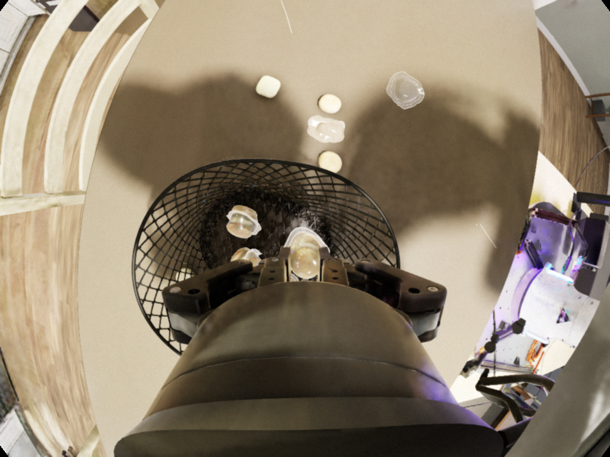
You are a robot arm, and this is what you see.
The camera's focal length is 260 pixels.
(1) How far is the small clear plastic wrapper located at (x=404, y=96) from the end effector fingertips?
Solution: 22 cm
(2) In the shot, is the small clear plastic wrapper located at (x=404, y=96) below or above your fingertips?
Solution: above
